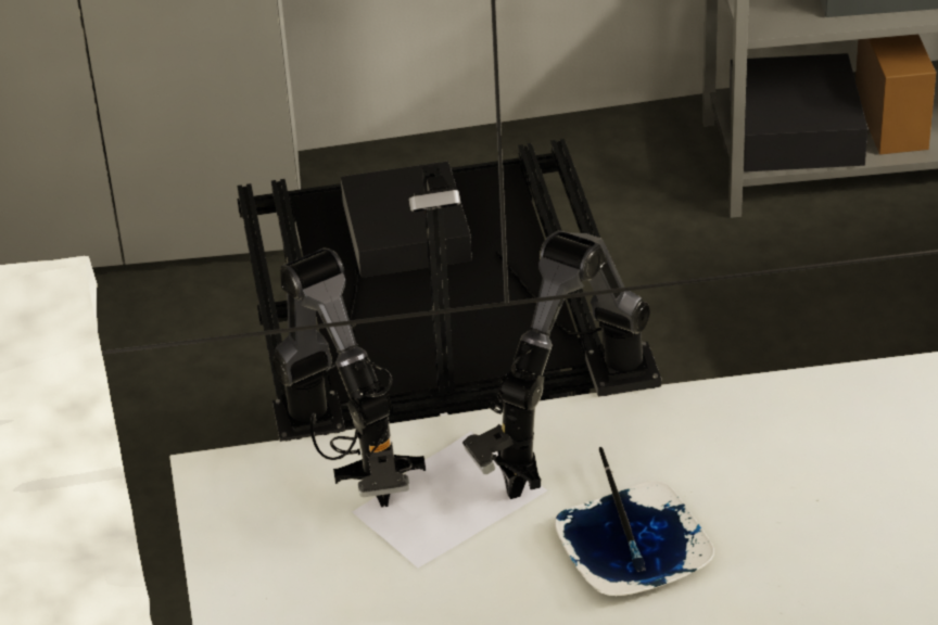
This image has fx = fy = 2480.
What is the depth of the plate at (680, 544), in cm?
459.8
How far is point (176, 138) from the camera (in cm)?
595.0
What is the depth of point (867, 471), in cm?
454.5
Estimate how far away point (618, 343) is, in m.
4.660
